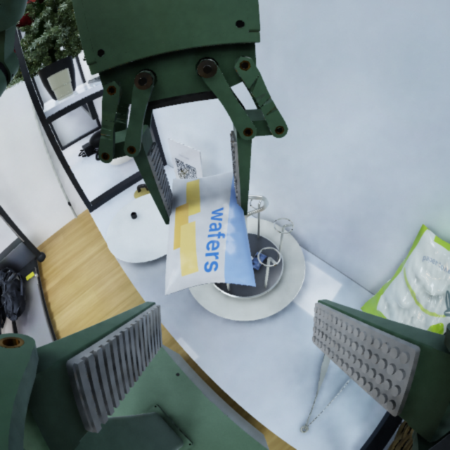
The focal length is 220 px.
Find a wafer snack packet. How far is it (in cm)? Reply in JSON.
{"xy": [213, 244], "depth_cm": 15.2}
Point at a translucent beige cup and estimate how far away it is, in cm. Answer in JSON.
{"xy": [58, 79], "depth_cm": 47.3}
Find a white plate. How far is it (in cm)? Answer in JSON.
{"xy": [288, 280], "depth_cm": 45.6}
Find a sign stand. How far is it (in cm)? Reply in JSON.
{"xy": [188, 163], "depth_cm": 58.3}
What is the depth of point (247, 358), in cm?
37.0
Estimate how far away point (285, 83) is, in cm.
30.5
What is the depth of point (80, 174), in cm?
94.5
